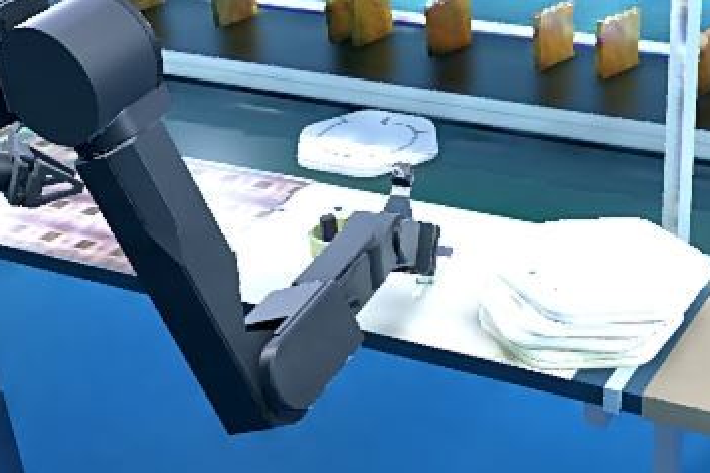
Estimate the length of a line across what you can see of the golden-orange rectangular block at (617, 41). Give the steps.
Actual span ≈ 11.3 cm
Endpoints: (617, 14), (617, 72)
Span in pixels = 72 − 14 = 58 px
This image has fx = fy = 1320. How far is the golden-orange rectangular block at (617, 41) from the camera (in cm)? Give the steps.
Distance from the camera = focal length × actual span / span in pixels = 1320 × 11.3 / 58 = 257.2 cm
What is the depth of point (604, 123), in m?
2.290
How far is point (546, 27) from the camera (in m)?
2.525
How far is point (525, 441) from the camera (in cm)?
284.7
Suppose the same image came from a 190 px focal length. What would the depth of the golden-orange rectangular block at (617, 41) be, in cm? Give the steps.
Distance from the camera = focal length × actual span / span in pixels = 190 × 11.3 / 58 = 37.0 cm
